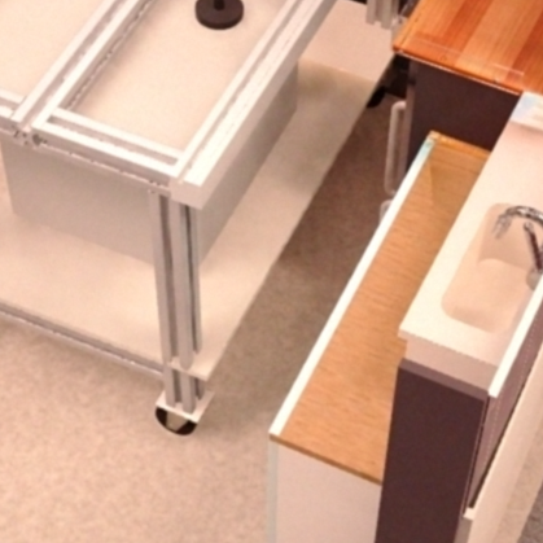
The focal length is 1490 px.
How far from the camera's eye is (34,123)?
65.47 inches

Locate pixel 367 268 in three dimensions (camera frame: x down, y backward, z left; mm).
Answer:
(-3, -1689, -109)

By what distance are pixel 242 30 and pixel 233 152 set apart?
215 millimetres

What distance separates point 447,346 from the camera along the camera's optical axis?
147.6cm

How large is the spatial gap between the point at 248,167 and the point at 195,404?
1.101 ft

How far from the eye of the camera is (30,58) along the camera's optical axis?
178.4 centimetres

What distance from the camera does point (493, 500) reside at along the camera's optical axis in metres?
1.700

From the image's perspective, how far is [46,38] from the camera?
1806mm

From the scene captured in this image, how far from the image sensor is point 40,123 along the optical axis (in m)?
1.663

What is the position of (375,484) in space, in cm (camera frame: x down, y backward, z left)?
(21.9, -153.6, -10.7)

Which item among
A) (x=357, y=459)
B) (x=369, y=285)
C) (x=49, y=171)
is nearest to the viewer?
(x=357, y=459)

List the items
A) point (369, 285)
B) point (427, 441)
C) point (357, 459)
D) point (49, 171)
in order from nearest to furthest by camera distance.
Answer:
point (427, 441), point (357, 459), point (369, 285), point (49, 171)

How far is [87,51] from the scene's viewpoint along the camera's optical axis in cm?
173.6

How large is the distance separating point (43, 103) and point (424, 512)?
0.632 m

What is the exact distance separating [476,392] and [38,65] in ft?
2.420

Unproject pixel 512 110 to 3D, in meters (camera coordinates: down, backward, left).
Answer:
(-0.189, -1.737, -0.283)

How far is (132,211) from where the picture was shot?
193.2cm

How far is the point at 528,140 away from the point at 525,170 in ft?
0.151

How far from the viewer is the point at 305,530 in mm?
1678

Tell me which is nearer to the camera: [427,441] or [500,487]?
[427,441]

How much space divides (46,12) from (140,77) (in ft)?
0.540

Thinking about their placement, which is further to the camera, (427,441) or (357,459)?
(357,459)
